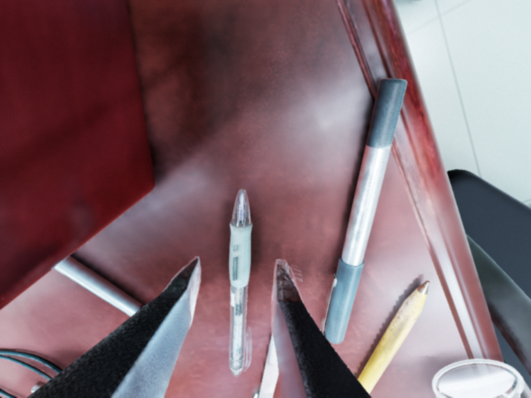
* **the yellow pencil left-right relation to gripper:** right
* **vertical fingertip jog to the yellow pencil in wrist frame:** 0.03 metres down
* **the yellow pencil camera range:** 0.13 metres
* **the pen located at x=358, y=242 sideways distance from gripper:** 0.05 metres right
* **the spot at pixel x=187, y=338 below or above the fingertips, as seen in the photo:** below
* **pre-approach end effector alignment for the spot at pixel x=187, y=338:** 0.04 metres left and 0.09 metres down
